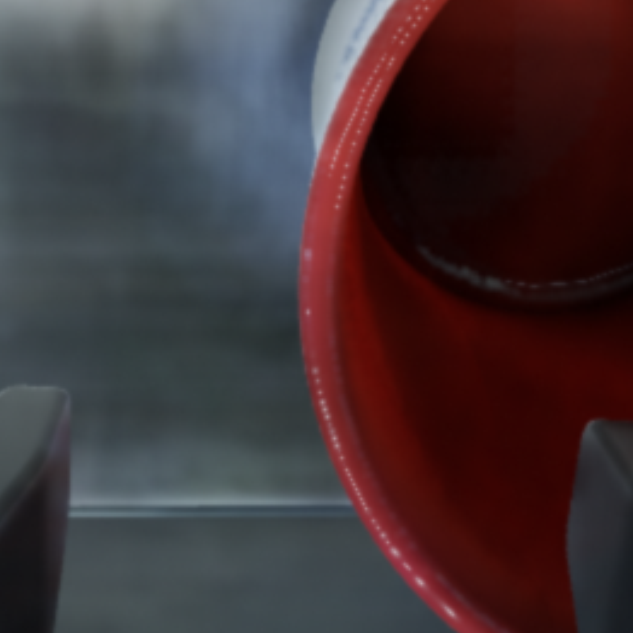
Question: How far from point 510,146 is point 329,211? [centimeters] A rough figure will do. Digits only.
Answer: 11

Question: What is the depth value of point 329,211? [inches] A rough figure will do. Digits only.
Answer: 6

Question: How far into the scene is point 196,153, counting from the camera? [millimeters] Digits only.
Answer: 251

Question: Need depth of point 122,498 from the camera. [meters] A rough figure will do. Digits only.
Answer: 0.27

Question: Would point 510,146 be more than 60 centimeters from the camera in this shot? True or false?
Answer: False

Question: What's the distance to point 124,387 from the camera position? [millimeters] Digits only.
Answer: 261

